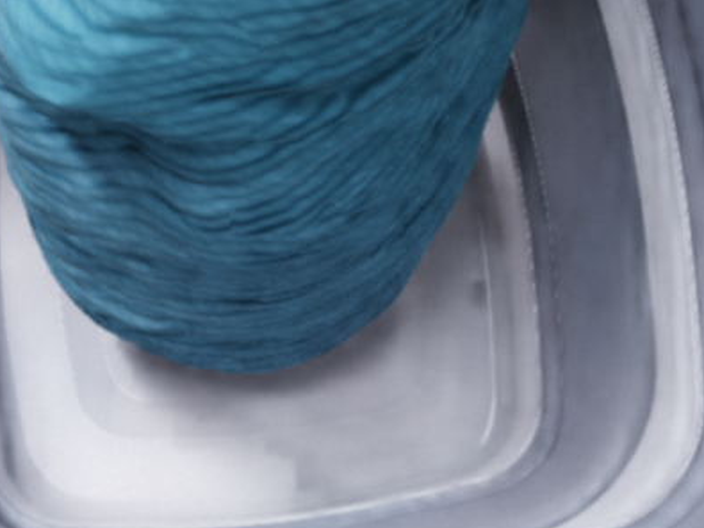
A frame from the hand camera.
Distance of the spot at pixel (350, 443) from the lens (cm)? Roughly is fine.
39 cm from the camera.
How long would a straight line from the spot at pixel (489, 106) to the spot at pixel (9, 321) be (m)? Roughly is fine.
roughly 0.15 m
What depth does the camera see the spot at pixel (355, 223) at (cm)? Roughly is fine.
Maybe 28 cm.
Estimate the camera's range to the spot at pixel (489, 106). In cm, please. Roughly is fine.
30 cm or so.
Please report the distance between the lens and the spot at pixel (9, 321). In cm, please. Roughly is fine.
Its depth is about 39 cm.
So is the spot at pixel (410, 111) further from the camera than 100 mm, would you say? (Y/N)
Y.
